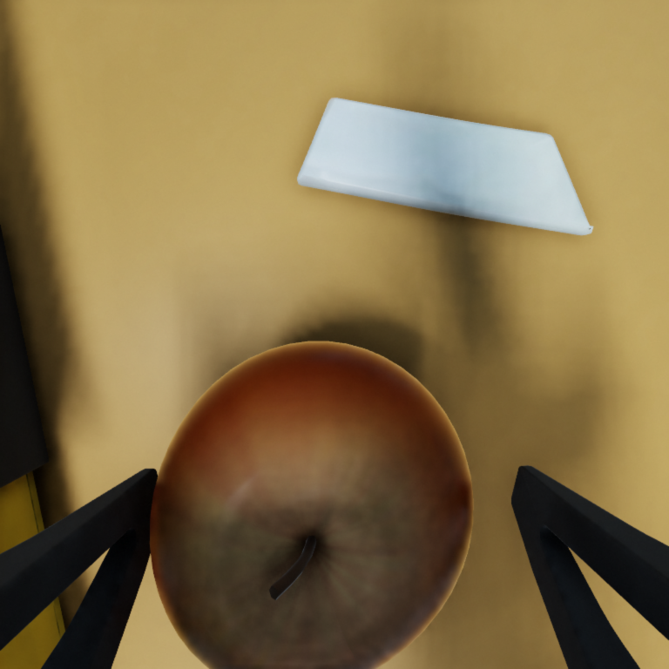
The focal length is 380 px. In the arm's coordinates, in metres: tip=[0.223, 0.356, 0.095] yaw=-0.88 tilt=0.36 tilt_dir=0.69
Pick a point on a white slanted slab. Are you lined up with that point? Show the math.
White slanted slab: at (352, 155)
Where the gripper would land: (336, 442)
Offset right in the image ≈ 0.007 m
Offset up in the image ≈ 0.099 m
Image right, in the arm's axes = (cos(yaw), sin(yaw)) = (cos(-0.88), sin(-0.88)) = (0.637, -0.771)
Image up, in the arm's axes = (-sin(yaw), cos(yaw)) = (0.771, 0.637)
Move = offset right × image right + offset up × image up = 0.007 × (0.637, -0.771) + 0.099 × (0.771, 0.637) = (0.081, 0.058) m
Target = tip + move = (0.223, 0.356) + (0.081, 0.058) = (0.304, 0.414) m
Length of the move = √(0.081² + 0.058²) = 0.100 m
Lined up (within 0.02 m)? 0.100 ≥ 0.02, so no
